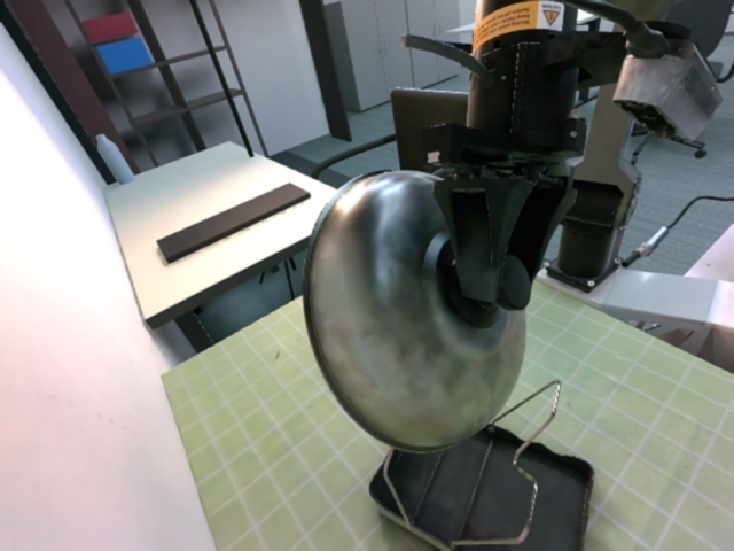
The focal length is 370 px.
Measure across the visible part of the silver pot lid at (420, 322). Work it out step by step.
True size ~ 18.4 cm
Endpoints: (319, 214), (501, 409)
Size in the image = sqrt((501 - 319)**2 + (409 - 214)**2) = 267 px
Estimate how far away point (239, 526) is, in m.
0.417
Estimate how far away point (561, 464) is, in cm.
40.3
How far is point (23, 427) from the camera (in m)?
0.219
